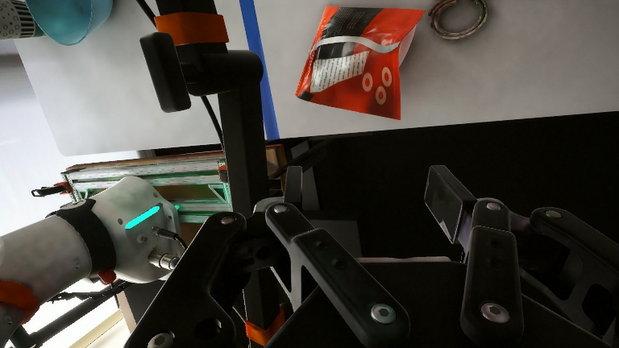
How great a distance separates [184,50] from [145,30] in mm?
467

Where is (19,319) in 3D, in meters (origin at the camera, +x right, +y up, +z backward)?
(-0.371, -0.186, -0.413)

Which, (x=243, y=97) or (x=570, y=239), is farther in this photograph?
(x=243, y=97)

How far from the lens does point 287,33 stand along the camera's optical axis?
445mm

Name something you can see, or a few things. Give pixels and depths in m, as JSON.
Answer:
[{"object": "rolled brown strap", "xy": [442, 3], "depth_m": 0.347}]

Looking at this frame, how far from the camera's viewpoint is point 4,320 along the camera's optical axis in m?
0.388

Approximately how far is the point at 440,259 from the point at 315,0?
40.4cm

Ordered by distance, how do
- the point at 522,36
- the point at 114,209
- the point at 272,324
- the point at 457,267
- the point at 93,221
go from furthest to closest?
the point at 114,209 > the point at 93,221 > the point at 522,36 > the point at 272,324 > the point at 457,267

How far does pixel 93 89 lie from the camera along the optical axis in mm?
654

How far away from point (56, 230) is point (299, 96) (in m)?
0.408

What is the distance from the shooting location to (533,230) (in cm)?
11.5

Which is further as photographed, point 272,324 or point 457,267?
point 272,324

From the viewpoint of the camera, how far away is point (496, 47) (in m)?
0.352

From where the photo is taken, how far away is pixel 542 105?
352 millimetres

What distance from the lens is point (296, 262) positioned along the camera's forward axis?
0.100 metres

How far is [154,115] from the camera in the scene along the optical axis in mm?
607

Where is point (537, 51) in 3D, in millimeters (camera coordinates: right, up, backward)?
(239, 129, -338)
